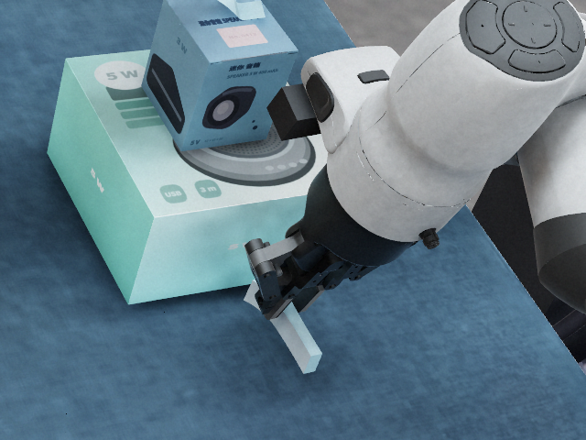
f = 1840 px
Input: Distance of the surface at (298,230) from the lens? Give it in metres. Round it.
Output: 1.18 m
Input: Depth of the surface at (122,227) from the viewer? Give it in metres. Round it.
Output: 1.29 m
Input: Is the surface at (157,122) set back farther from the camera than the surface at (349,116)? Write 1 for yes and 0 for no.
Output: 1
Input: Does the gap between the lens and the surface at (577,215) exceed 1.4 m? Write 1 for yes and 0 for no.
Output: 0
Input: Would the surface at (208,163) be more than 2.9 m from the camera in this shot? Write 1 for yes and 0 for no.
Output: 0
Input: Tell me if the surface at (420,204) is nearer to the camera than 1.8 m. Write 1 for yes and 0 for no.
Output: 1
